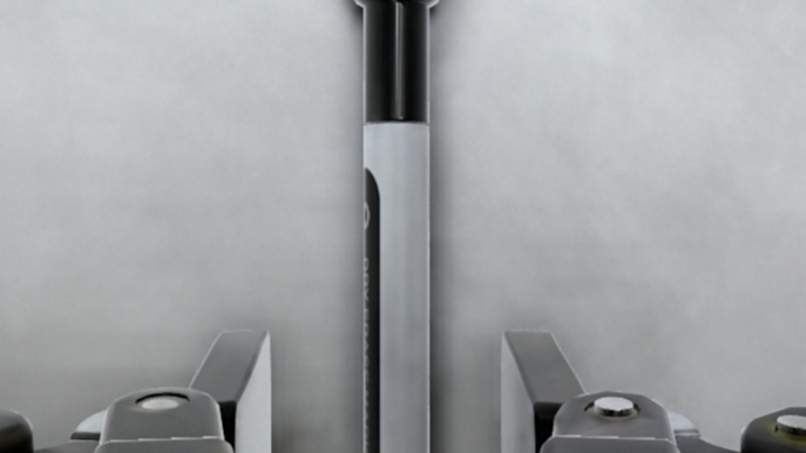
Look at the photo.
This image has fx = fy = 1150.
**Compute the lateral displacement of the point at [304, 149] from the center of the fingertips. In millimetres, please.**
left by 13

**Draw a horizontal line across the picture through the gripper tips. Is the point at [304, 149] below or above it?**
above

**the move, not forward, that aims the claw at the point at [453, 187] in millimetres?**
right by 11; up by 29

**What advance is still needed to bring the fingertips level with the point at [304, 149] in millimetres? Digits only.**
17

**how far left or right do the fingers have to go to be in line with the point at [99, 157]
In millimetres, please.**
left by 46

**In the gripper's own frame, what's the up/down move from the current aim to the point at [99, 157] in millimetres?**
up by 34

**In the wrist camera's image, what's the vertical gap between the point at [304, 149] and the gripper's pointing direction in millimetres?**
up by 35

